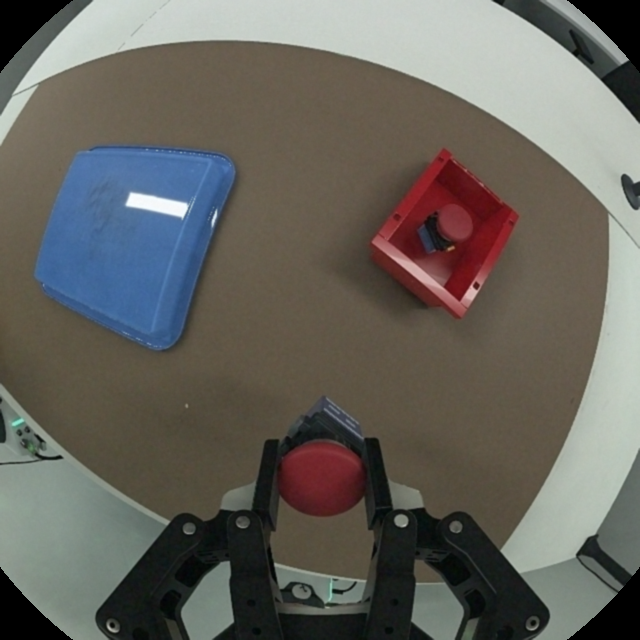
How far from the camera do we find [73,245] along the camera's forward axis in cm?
27.4

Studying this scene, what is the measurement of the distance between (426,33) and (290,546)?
35.96 inches

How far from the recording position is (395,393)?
0.314 m

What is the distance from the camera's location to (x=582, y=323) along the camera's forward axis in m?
0.314

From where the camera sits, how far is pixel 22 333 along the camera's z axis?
12.28 inches

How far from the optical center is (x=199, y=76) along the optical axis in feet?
0.995

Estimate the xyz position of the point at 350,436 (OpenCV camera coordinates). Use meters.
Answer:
(0.016, 0.061, 0.136)

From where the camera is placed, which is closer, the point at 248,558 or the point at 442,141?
the point at 248,558

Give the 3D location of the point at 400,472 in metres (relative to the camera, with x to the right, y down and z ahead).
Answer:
(0.105, 0.200, 0.317)

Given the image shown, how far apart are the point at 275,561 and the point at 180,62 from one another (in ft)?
2.819

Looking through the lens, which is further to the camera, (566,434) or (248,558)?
(566,434)

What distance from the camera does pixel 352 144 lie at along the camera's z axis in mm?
308

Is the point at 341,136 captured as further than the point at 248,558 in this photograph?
Yes

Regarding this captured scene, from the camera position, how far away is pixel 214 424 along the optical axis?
0.315 m

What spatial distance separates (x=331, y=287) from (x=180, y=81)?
43.9 cm

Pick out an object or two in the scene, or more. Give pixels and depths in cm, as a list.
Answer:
- red bin (478,255): 26.0 cm
- red button (329,486): 10.1 cm
- blue tray (120,235): 27.4 cm

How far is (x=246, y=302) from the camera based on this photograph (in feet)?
1.023

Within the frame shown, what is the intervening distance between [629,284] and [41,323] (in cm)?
113.6
